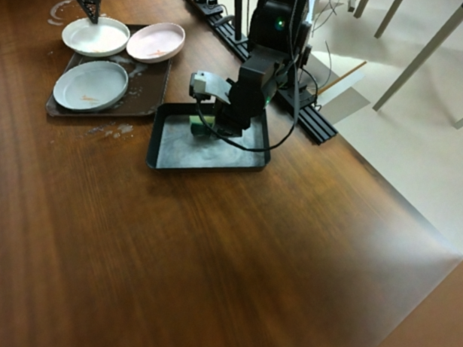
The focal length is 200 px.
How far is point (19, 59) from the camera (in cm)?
61.6
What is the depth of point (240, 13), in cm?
58.3
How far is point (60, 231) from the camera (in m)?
0.40
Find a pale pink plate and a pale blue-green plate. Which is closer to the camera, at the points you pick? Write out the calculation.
Pale pink plate: at (157, 49), depth ≈ 63.7 cm
Pale blue-green plate: at (80, 82), depth ≈ 57.2 cm
Depths: 57.2 < 63.7
Answer: pale blue-green plate
